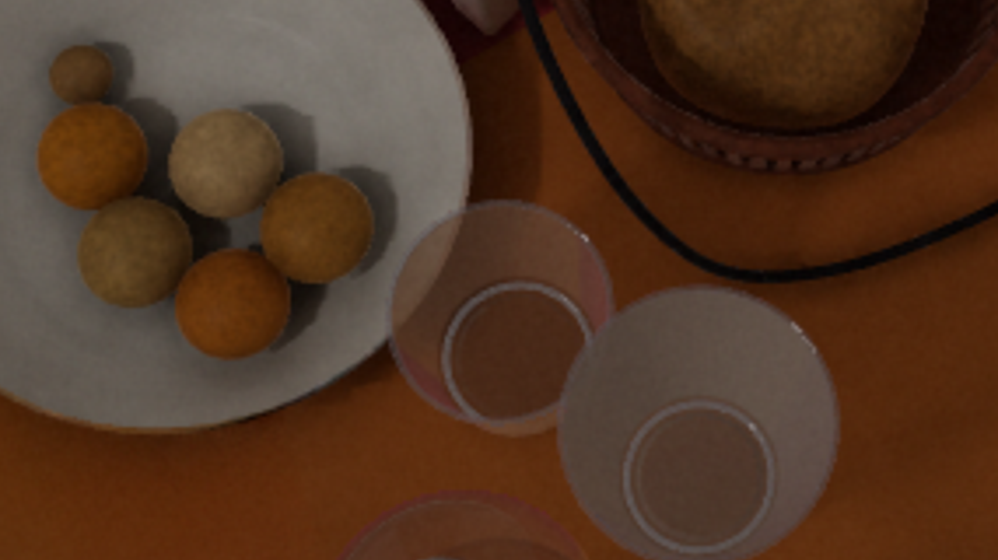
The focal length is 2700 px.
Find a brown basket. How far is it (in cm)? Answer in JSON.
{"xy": [926, 82], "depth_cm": 97.6}
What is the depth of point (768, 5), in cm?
92.2
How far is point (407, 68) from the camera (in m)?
0.948
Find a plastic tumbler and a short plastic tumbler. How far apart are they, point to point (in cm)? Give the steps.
Plastic tumbler: pixel (740, 386), depth ~ 91.5 cm
Short plastic tumbler: pixel (541, 281), depth ~ 94.8 cm
Gap in the image plane ~ 7.9 cm
Depth gap = 94.8 - 91.5 = 3.3 cm
Distance = sqrt(gap in the image plane**2 + depth gap**2) = sqrt(7.9**2 + 3.3**2) = 8.6 cm
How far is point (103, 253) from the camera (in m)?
0.909
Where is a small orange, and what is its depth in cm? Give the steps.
Position in the image: (239, 309)
Edges: (175, 304), (289, 304)
Size in the image = 289 - 175 = 114 px
Physical size ~ 3.8 cm
Distance = focal length * physical size / size in the image = 2700 * 3.8 / 114 = 90.0 cm
